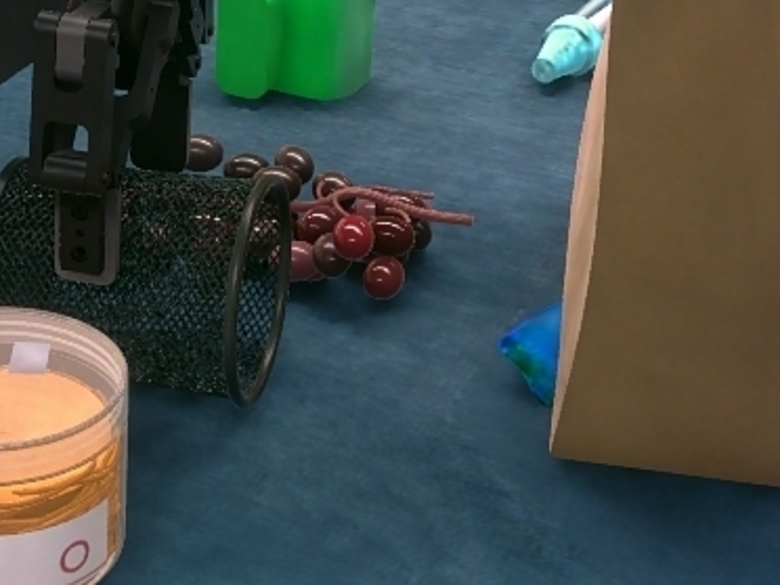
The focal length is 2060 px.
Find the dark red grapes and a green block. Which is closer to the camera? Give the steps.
Dark red grapes: at (336, 229), depth ≈ 82.9 cm
Green block: at (317, 49), depth ≈ 101.0 cm
Depths: 82.9 < 101.0
Closer: dark red grapes
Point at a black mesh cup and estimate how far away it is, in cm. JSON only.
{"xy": [13, 254], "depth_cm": 77.3}
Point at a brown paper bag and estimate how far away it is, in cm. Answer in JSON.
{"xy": [676, 298], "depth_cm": 72.4}
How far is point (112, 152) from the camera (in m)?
0.691
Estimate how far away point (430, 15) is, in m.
1.134
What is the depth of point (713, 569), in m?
0.707
